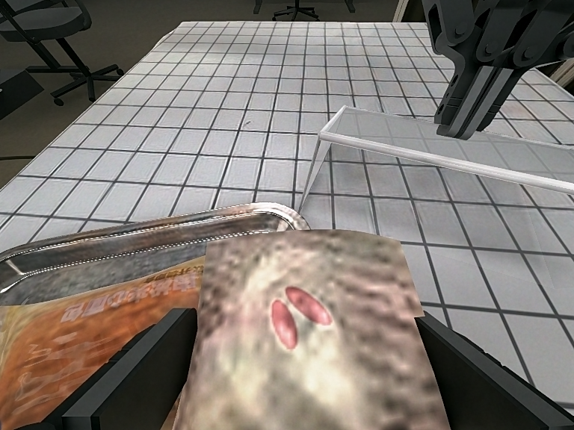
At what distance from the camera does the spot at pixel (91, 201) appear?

19.5 cm.

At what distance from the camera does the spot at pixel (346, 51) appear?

37.4 cm.

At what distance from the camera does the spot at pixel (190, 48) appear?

39.5 cm.

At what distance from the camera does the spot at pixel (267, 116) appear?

26.6 cm.

